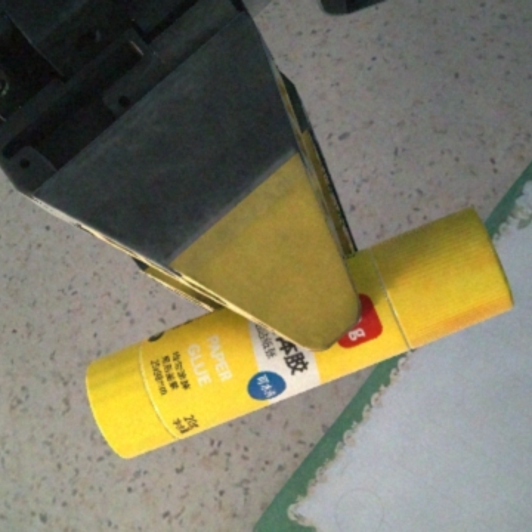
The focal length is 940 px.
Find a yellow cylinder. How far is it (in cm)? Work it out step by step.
Pixel: (452, 287)
Endpoints: (388, 298), (497, 254)
Apparent size = √((497 − 388)² + (298 − 254)²) = 118 px
True size ≈ 2.5 cm
Distance from the camera = focal length × true size / apparent size = 940 × 2.5 / 118 = 19.9 cm
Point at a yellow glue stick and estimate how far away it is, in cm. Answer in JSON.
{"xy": [176, 396], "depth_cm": 21.0}
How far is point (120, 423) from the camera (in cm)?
21.3
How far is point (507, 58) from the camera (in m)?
0.394
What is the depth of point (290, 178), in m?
0.186
